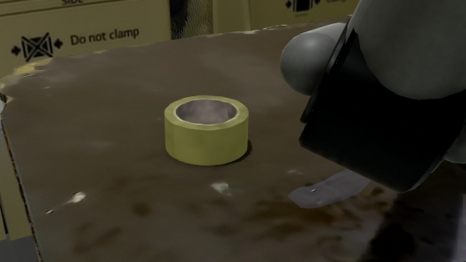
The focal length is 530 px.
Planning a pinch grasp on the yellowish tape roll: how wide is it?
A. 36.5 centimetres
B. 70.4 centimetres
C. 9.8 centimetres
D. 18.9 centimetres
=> C.
